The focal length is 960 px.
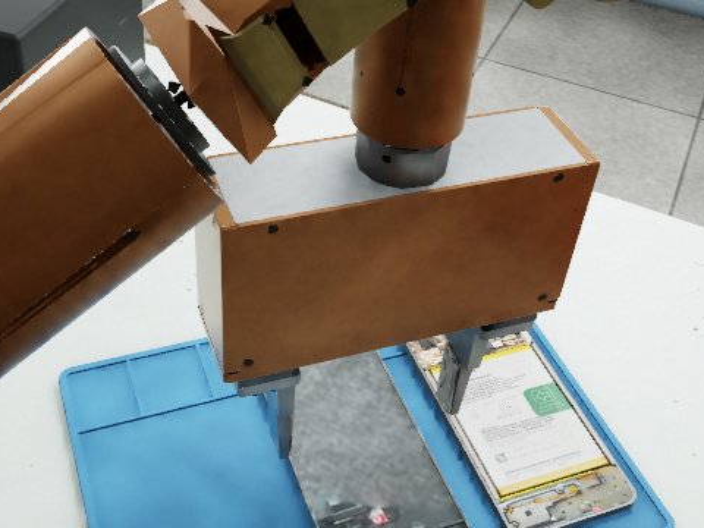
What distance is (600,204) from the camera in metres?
0.69

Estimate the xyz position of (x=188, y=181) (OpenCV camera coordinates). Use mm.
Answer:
(-41, -21, 242)

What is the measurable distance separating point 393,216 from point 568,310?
0.913 ft

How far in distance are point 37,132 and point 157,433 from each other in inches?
11.95

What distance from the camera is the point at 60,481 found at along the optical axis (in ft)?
1.60

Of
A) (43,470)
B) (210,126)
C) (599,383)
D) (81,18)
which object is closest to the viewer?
(43,470)

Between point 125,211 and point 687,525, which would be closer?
point 125,211

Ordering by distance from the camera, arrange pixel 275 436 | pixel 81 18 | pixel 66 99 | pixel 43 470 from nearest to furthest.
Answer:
pixel 66 99 → pixel 275 436 → pixel 43 470 → pixel 81 18

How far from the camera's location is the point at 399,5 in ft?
0.86

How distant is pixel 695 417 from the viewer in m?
0.55

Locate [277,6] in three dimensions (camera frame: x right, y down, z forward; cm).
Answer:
(-1.9, -6.6, 24.6)

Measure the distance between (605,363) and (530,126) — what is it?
22.6 cm

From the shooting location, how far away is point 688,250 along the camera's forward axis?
0.66 metres

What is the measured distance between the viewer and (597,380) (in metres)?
0.56

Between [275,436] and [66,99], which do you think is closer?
[66,99]

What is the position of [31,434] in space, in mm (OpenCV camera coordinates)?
(-170, 91, 507)

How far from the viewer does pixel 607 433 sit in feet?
1.73

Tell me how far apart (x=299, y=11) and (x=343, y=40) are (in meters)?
0.02

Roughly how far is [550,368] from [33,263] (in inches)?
14.81

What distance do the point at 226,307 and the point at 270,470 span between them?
0.17 metres

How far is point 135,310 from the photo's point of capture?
579 mm

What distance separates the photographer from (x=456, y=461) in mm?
509

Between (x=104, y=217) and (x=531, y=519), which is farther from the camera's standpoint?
(x=531, y=519)
